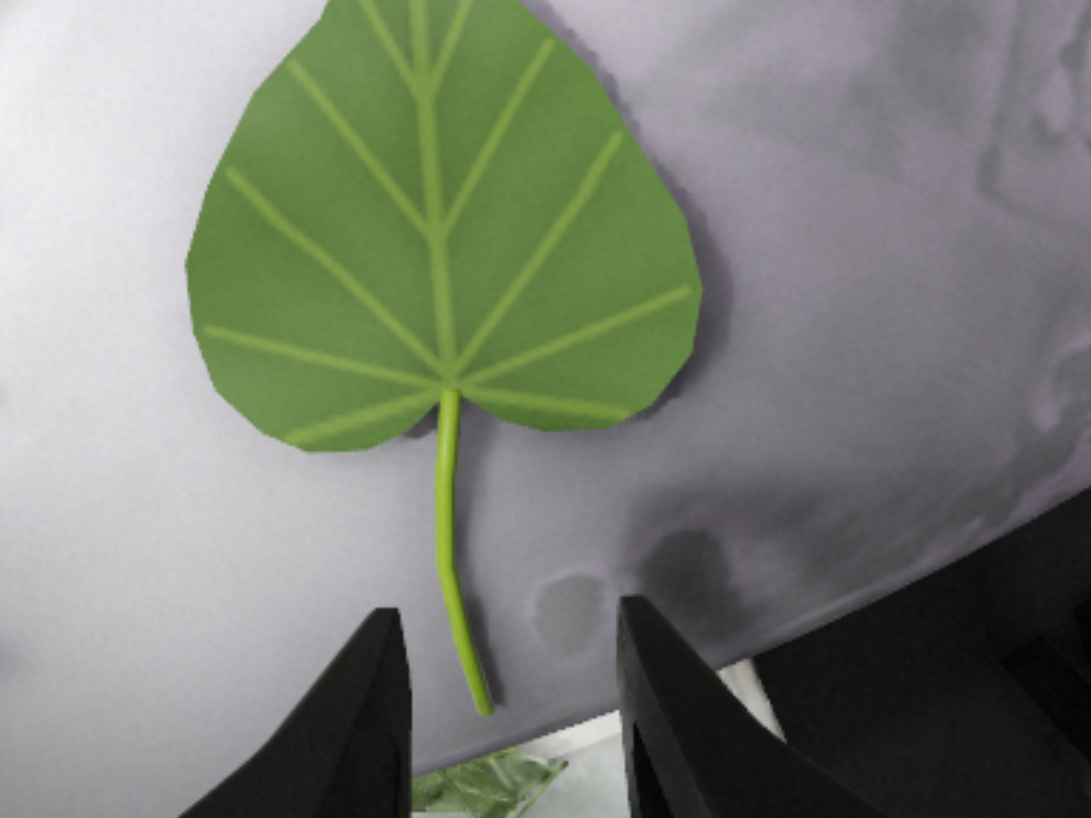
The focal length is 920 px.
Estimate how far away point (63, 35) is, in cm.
13.1
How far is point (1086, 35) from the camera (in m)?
0.130
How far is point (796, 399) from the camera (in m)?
0.140
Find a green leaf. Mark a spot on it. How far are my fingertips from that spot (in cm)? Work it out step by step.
Where the fingertips would meet: pixel (511, 640), depth: about 10.3 cm
Green leaf: pixel (492, 166), depth: about 12.7 cm
Forward = object depth - fingertip depth = 12.7 - 10.3 = 2.4 cm
Right of the fingertips: about -0.2 cm
Down from the fingertips: about -5.9 cm
Total distance = sqrt(forward^2 + right^2 + down^2) = sqrt(2.4^2 + (-0.2)^2 + (-5.9)^2) = 6.4 cm
